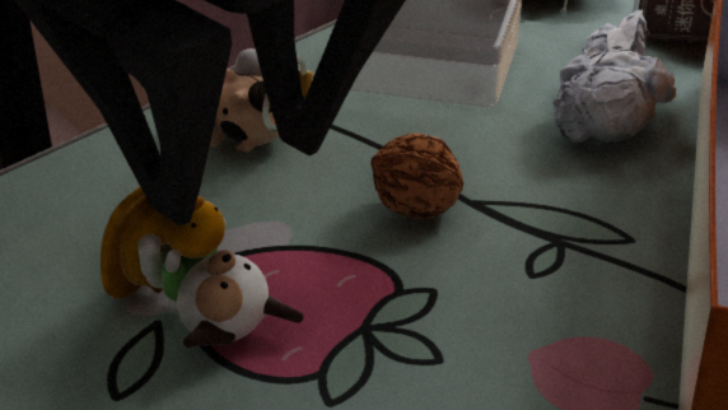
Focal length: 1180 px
Question: How far away does the spot at pixel (616, 409) sit from the point where this was shot, in centimetres? Answer in JSON.
Answer: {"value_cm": 33.8}

Question: Determine whether the dog figurine at (206, 301) or the white crumpled tissue at (617, 99) is closer to the camera. Answer in JSON.
Answer: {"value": "dog figurine"}

Question: Give an estimate of the distance between the white crumpled tissue at (617, 99) and the brown walnut at (435, 185). Answer in centimetres. Answer in JSON.
Answer: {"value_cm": 8.6}

Question: camera to the brown walnut at (435, 185) distance pls
Answer in centimetres. Answer in JSON.
Answer: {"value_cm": 40.2}

Question: The spot at pixel (149, 82) — depth, in centimetres? Answer in JSON.
Answer: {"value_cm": 27.7}

Question: Estimate the distance that separates the dog figurine at (206, 301) and the spot at pixel (63, 304). Answer in centimetres. Answer in JSON.
Answer: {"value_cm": 6.0}

Question: please estimate depth for the spot at pixel (77, 327)
Answer in centimetres. Answer in JSON.
Answer: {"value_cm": 36.8}

Question: What's the distance to the spot at pixel (224, 354) from the camera position, in centimetres? Answer in JSON.
Answer: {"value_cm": 35.7}

